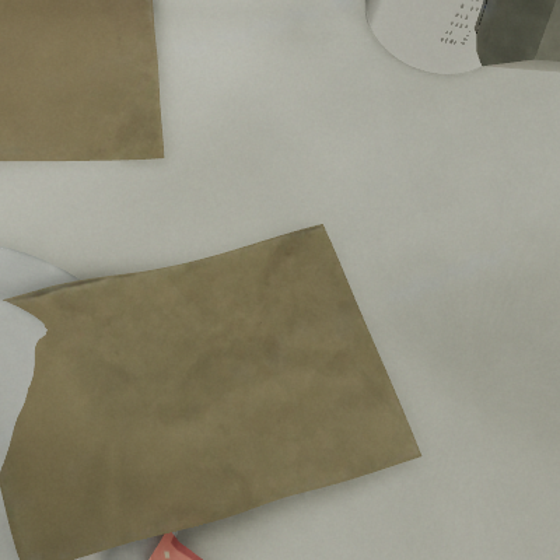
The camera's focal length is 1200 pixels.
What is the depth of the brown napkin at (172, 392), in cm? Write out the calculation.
Physical size ~ 15.3 cm
Edges: (11, 436), (372, 338)
Apparent size = sqrt((372 - 11)**2 + (436 - 338)**2) = 374 px
Depth = focal length * physical size / apparent size = 1200 * 15.3 / 374 = 49.1 cm
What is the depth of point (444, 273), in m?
0.510
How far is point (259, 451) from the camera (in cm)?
46.6
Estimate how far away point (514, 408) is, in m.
0.488
